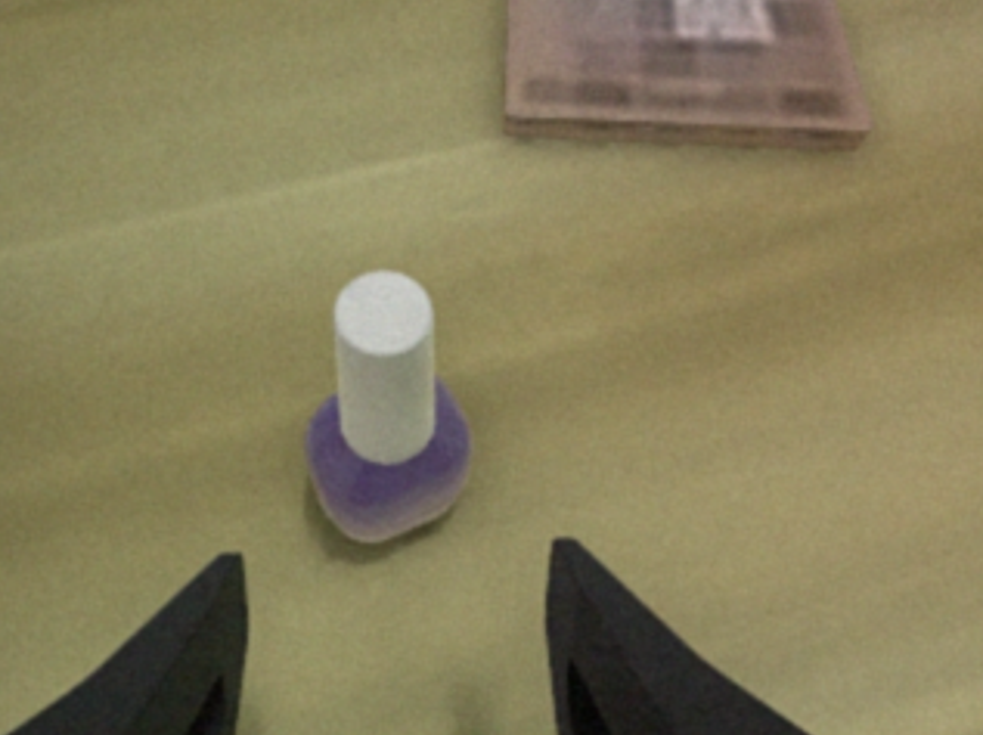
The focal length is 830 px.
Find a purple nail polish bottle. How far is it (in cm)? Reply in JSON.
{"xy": [413, 491], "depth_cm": 15.5}
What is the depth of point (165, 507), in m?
0.183
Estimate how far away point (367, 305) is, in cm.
11.8
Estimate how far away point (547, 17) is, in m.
0.247
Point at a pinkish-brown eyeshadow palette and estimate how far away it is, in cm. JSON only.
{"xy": [758, 26], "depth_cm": 24.6}
